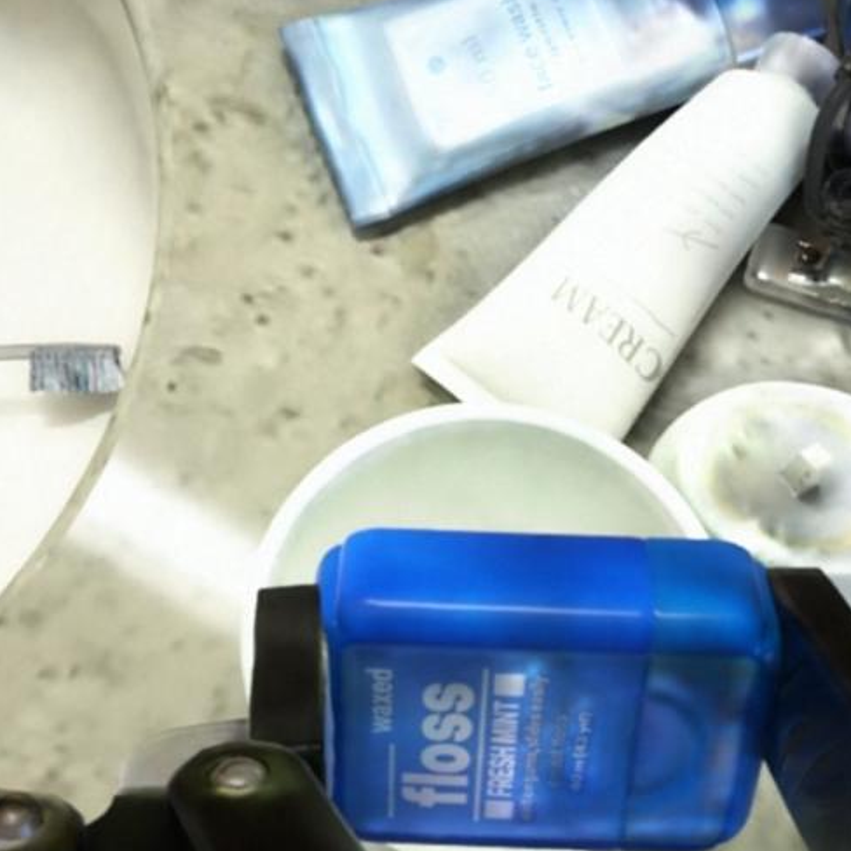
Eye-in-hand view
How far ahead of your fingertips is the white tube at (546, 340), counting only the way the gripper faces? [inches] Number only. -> 6.0
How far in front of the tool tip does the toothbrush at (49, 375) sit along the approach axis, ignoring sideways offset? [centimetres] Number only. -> 25.8
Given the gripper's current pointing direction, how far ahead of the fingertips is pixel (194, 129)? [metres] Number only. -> 0.206
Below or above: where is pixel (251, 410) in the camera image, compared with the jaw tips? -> above
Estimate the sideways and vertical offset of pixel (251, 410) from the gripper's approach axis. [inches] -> left 1.5; down 0.9
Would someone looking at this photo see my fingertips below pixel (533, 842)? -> no
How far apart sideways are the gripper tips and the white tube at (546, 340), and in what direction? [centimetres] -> right 2.4
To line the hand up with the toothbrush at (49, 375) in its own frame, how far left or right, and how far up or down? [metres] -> left 0.100; down 0.043
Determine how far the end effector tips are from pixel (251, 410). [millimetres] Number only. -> 167
